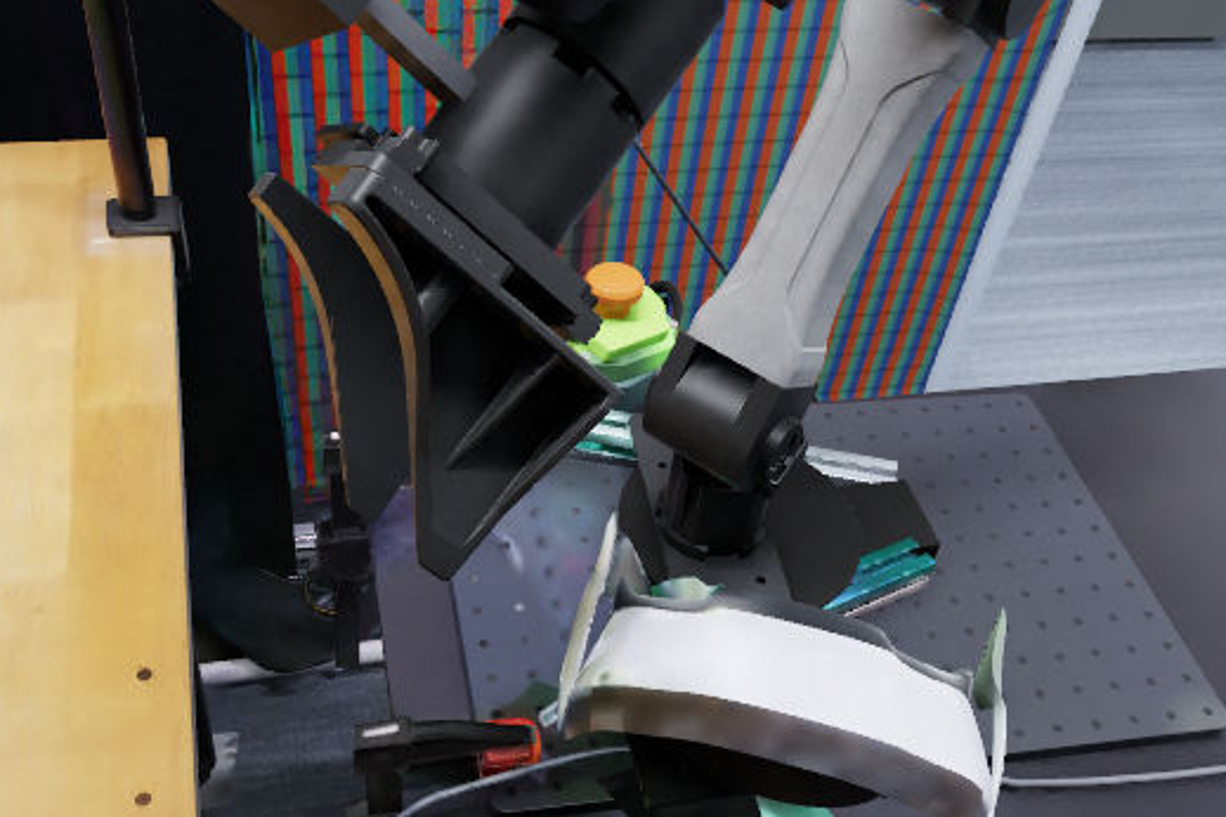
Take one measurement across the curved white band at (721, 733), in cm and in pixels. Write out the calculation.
Actual size ≈ 18.1 cm
Opposite edges: (557, 692), (996, 802)
Apparent size = sqrt((996 - 557)^2 + (802 - 692)^2) = 453 px
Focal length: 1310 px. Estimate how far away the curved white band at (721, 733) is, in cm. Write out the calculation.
Distance from the camera = focal length * actual size / apparent size = 1310 * 18.1 / 453 = 52.3 cm
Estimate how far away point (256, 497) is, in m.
1.727
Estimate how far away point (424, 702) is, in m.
0.764
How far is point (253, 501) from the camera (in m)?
1.729
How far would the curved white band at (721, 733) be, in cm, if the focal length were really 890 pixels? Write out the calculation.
Distance from the camera = focal length * actual size / apparent size = 890 * 18.1 / 453 = 35.6 cm
